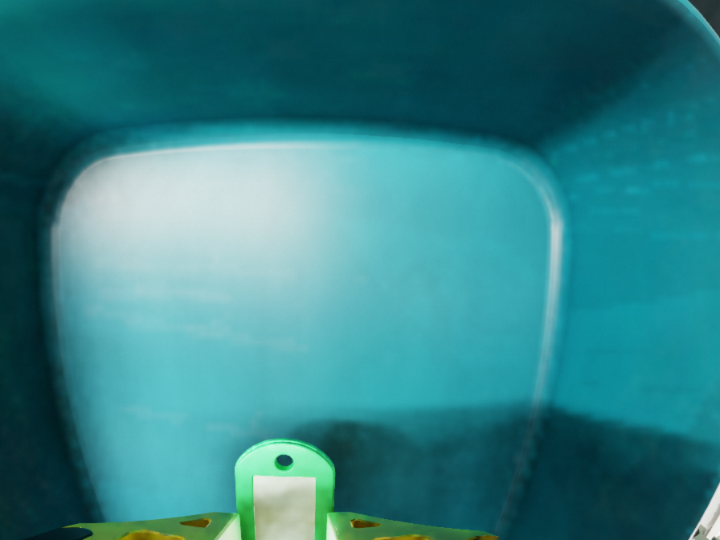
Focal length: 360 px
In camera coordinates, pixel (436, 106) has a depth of 70 mm.
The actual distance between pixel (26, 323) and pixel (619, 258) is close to 150 mm.
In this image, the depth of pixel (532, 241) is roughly 91 mm.
